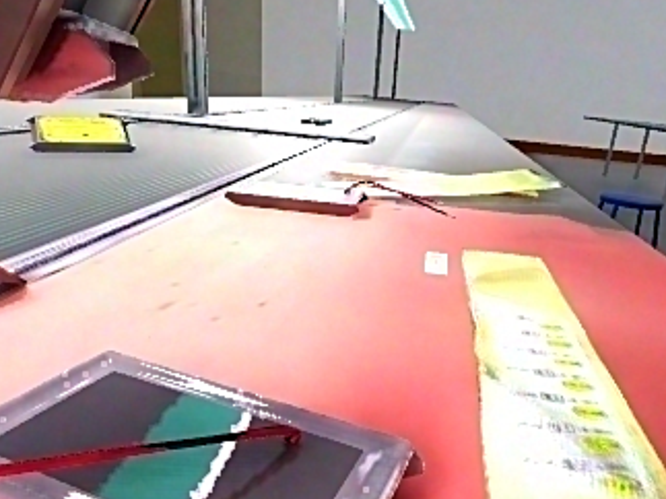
How far is the yellow battery pack at 102,141 from where the picture was taken?
70.8 cm
between the spot at 11,215 and the spot at 627,431 which is further from camera
the spot at 11,215
Find the distance between the pale yellow strip at 462,182 and the yellow battery pack at 102,141.
47.1 cm
Compare the depth of the pale yellow strip at 462,182 and the spot at 176,246. Which is farther?
the pale yellow strip at 462,182
Say which is more distant from the camera: the spot at 304,246 or the spot at 56,172.
the spot at 56,172
Going by depth from the camera, is the spot at 475,291 the nearer one relative to the spot at 275,396?
no
